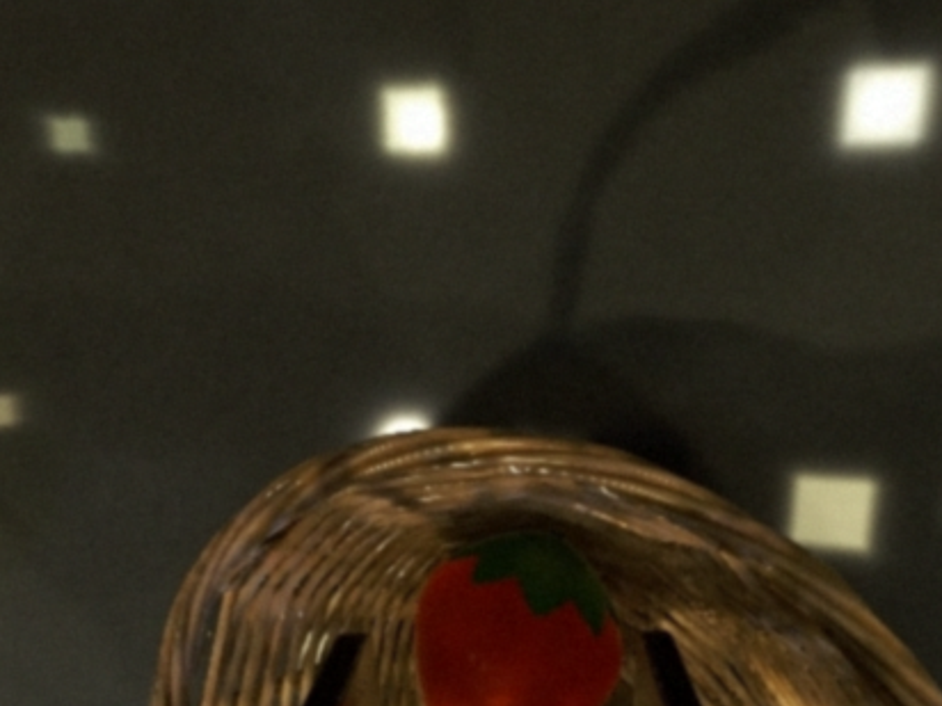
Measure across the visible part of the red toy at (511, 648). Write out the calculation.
Real size: about 4.2 cm
Edge pixels: (418, 680), (616, 613)
Size in pixels = sqrt((616 - 418)^2 + (680 - 613)^2) = 209 px
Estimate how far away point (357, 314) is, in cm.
16.1
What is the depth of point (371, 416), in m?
0.166
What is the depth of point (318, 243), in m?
0.160
